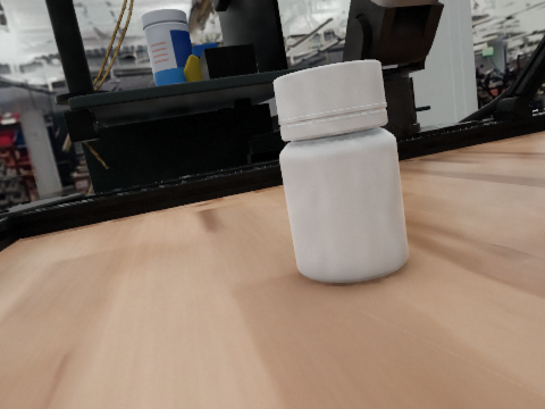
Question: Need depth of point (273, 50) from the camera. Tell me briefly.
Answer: That's 85.7 centimeters.

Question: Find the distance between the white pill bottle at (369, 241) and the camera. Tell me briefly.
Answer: Its depth is about 13.1 centimeters.

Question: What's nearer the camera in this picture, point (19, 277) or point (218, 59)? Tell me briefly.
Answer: Pretty sure it's point (19, 277).

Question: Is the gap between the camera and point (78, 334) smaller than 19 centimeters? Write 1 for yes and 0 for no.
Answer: 1

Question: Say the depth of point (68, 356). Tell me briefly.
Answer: That's 12.1 centimeters.

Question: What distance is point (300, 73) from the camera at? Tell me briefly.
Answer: 12.6 centimeters, roughly.

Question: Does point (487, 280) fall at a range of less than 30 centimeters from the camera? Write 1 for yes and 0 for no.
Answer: 1

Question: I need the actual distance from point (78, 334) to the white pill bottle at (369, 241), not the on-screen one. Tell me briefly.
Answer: Straight line: 10.1 centimeters.

